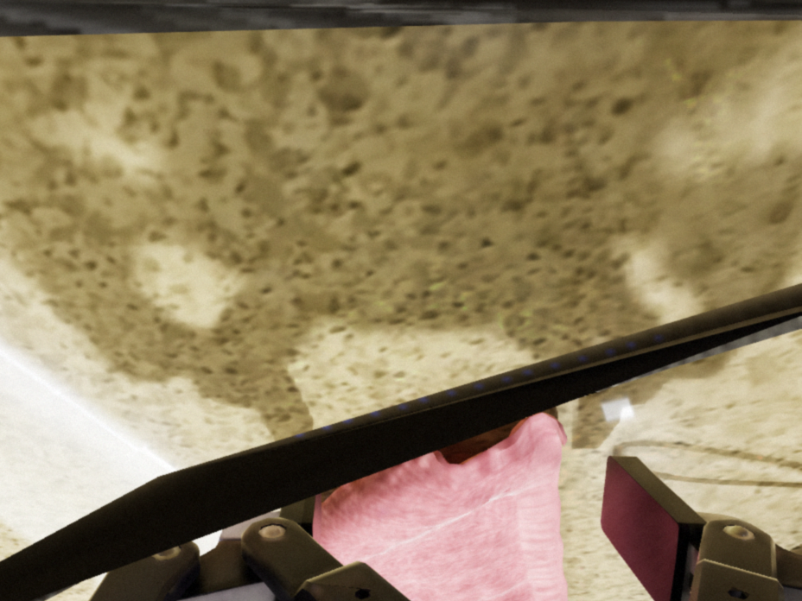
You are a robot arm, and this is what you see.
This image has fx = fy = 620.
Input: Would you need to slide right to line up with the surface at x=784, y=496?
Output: yes
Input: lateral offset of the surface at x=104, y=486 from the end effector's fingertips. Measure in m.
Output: left: 0.103 m
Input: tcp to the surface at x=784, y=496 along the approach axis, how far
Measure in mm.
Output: approximately 22 mm
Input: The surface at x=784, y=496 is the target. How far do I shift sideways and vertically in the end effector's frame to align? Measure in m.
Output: right: 0.110 m, down: 0.018 m
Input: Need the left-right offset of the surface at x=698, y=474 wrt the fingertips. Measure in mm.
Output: right: 76 mm
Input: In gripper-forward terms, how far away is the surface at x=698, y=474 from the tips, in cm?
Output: approximately 1.4 cm
